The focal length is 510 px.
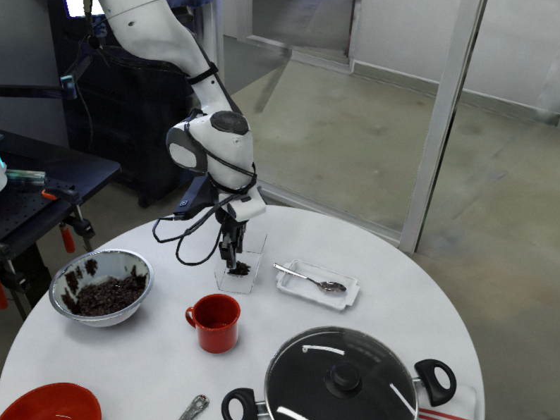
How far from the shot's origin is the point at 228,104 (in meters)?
1.042

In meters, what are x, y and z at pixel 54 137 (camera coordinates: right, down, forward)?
(-1.147, -0.371, 2.619)

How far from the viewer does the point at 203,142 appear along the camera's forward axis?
0.950m

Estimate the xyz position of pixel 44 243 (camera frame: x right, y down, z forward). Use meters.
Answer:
(-1.050, 0.151, 2.289)

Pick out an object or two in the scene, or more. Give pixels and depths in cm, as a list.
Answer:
- black pot (436, 398): 80.6 cm
- silver bowl (68, 278): 105.1 cm
- glass pot lid (309, 387): 78.3 cm
- large silver spoon (189, 414): 87.8 cm
- red cup (227, 311): 101.6 cm

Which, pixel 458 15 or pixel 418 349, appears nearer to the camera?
pixel 418 349

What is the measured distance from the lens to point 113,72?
2135mm

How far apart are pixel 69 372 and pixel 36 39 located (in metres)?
1.909

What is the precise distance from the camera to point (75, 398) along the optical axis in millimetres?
865

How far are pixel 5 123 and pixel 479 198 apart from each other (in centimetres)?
238.3

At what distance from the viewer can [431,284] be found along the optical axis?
1157 millimetres

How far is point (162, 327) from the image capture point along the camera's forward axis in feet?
3.389

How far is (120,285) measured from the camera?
1.108 m

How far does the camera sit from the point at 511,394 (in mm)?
1762

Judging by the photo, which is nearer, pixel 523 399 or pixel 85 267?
pixel 85 267

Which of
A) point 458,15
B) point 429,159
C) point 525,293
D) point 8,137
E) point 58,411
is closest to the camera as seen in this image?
point 58,411

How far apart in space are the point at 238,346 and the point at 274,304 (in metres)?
0.132

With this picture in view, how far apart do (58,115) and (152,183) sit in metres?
0.659
